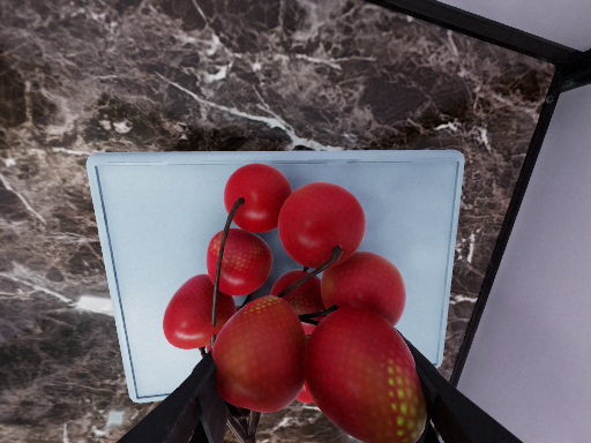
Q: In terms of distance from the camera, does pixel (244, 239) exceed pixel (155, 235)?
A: nope
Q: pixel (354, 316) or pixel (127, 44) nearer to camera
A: pixel (354, 316)
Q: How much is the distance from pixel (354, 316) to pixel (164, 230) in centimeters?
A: 14 centimetres
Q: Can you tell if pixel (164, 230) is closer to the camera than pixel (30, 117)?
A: yep
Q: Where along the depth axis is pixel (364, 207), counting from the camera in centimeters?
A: 16 centimetres
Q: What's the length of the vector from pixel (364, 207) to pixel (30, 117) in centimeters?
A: 31 centimetres
